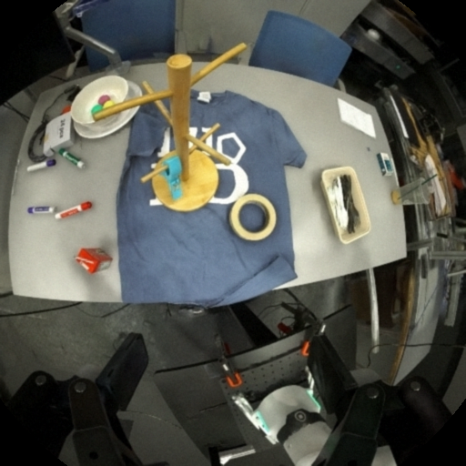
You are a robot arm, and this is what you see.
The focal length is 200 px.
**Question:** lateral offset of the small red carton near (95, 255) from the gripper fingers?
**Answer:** left: 29.4 centimeters

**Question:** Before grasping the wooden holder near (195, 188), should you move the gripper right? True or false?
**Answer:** false

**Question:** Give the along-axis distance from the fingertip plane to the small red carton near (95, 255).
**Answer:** approx. 25.2 centimeters

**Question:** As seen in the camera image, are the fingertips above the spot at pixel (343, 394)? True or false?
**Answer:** true

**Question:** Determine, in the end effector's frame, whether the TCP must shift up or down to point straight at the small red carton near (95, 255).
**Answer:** down

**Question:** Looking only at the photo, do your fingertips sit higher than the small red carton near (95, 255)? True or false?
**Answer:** false

